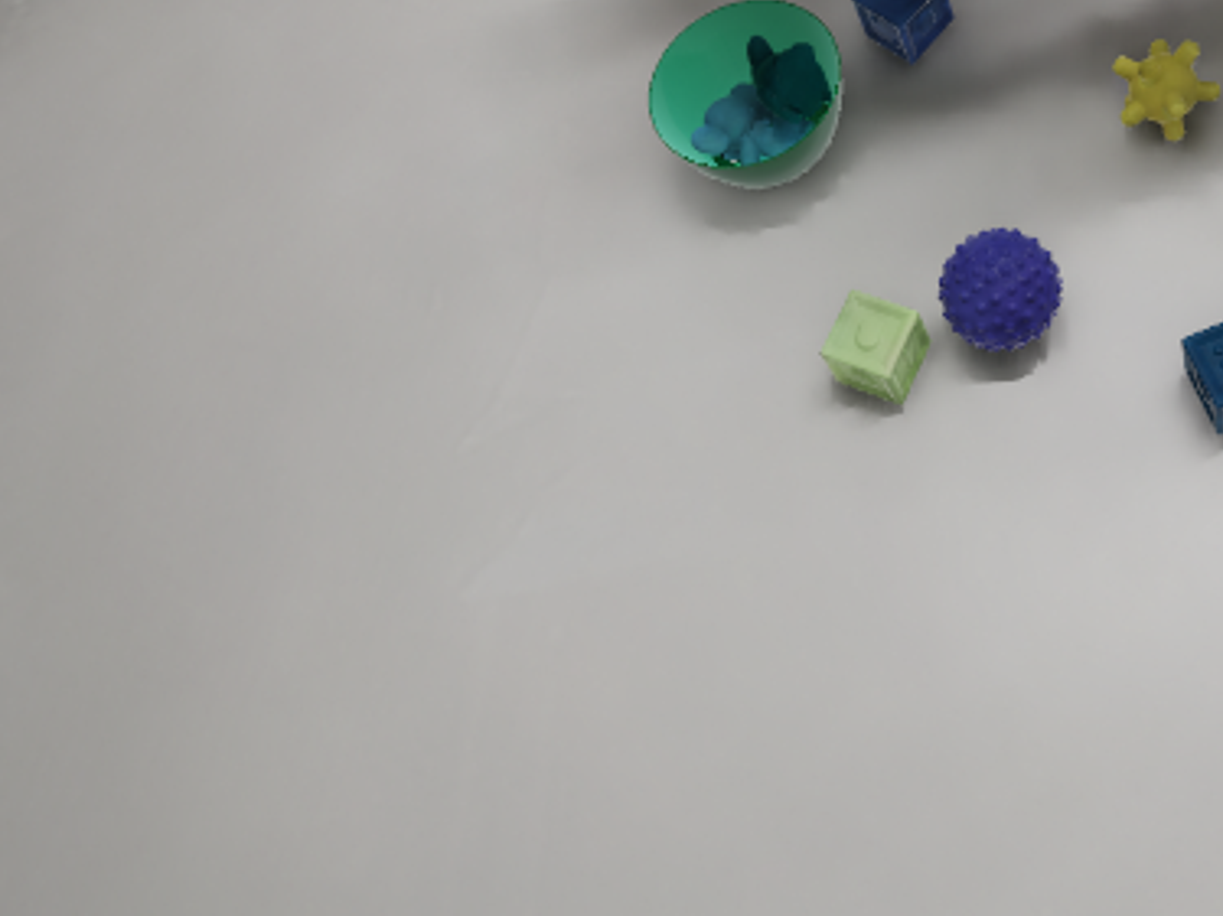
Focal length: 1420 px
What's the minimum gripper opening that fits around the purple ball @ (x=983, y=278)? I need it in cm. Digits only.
8.4
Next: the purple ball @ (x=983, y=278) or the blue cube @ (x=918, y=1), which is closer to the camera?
purple ball
